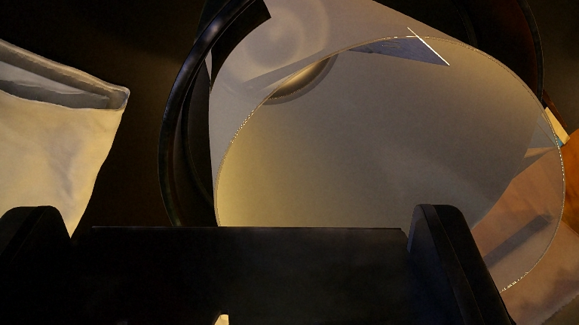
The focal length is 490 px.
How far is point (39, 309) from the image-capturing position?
5.9cm

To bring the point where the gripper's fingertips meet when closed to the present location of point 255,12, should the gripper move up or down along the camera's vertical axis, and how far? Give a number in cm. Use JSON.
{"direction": "up", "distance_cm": 11.9}

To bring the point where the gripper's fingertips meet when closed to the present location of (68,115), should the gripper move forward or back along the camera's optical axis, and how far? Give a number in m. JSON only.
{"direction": "forward", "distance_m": 0.413}

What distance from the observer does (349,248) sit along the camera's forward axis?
0.080m

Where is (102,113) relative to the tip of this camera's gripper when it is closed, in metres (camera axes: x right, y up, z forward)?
(-0.189, 0.062, 0.428)

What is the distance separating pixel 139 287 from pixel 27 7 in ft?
1.649

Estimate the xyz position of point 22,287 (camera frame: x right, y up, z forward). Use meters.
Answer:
(-0.035, -0.017, 0.064)

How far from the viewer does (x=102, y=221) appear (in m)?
0.628

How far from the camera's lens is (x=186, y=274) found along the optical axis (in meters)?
0.070

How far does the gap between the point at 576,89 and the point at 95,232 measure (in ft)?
2.646

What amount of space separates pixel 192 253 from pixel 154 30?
48.7 cm

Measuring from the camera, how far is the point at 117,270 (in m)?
0.071

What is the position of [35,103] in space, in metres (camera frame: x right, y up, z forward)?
(-0.250, 0.058, 0.479)

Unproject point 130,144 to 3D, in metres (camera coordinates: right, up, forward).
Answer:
(-0.190, 0.021, 0.582)

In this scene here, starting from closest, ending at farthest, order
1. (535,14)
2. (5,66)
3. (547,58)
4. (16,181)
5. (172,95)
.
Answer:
(172,95) → (5,66) → (16,181) → (535,14) → (547,58)

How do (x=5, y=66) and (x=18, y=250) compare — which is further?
(x=5, y=66)

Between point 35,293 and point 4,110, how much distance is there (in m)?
0.507

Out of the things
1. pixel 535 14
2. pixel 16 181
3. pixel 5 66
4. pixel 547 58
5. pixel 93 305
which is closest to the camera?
pixel 93 305

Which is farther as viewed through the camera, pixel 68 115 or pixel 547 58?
pixel 547 58

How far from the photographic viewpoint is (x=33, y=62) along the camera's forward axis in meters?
0.496

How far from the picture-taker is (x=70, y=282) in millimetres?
67

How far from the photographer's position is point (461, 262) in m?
0.062

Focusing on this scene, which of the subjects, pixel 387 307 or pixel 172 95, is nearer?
pixel 387 307

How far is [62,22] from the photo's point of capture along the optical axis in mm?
492

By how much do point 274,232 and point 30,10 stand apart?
493 millimetres

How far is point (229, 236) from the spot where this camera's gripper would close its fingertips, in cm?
0.4

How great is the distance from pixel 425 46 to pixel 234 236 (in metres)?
0.299
